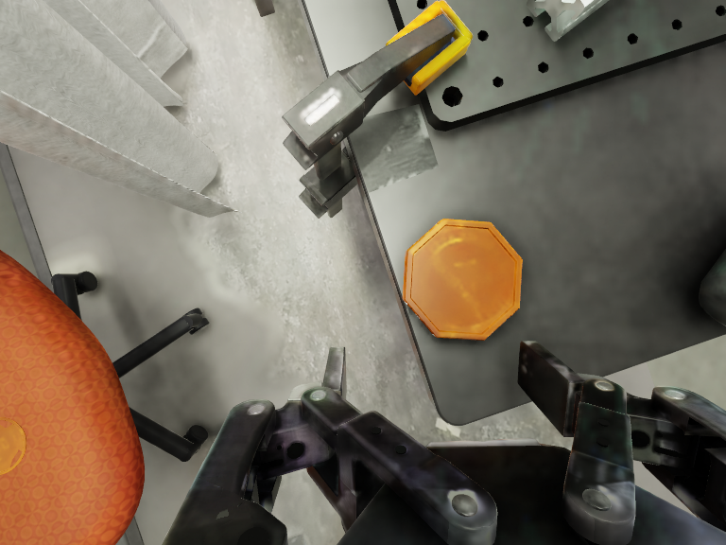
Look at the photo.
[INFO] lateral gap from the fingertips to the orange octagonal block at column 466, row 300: 2.6 centimeters to the right.
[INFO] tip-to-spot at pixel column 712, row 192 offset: 17.0 centimeters to the right, 7.6 centimeters up, 4.7 centimeters forward.
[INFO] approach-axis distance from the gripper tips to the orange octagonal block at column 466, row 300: 2.6 centimeters.
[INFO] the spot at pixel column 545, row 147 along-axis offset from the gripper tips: 5.1 centimeters.
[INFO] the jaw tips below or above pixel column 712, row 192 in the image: Below.
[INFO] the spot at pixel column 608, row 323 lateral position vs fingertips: 10.9 centimeters to the right.
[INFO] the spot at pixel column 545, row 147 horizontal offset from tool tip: 7.3 centimeters to the right.
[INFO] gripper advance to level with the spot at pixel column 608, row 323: 3.1 centimeters.
